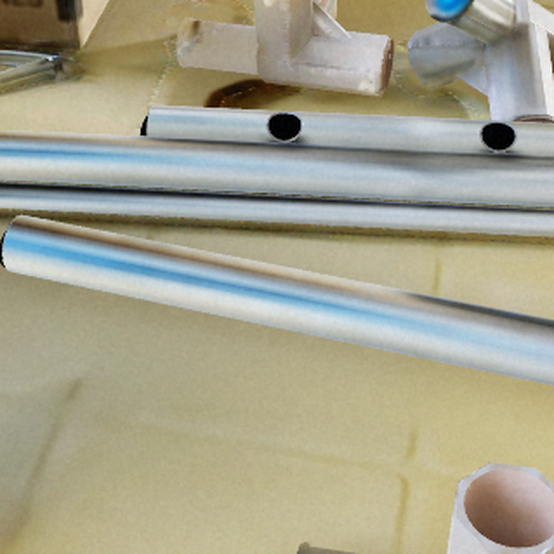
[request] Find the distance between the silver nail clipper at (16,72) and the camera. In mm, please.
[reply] 465 mm
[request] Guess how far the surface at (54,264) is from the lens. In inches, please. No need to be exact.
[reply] 14 in
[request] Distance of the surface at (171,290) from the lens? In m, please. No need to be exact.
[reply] 0.36 m
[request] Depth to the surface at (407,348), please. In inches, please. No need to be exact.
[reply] 13 in
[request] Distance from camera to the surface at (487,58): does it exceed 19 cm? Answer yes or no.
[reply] yes
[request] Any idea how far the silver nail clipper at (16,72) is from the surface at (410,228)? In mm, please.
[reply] 195 mm
